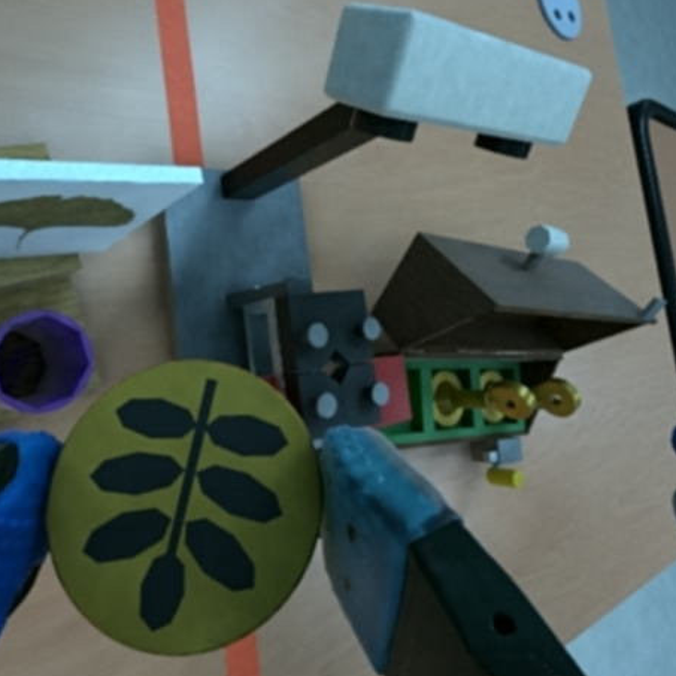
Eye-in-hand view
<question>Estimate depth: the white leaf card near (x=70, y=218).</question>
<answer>approx. 20.2 centimeters</answer>
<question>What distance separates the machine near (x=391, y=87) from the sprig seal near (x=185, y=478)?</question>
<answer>approx. 13.0 centimeters</answer>
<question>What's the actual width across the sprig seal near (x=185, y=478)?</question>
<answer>approx. 4.0 centimeters</answer>
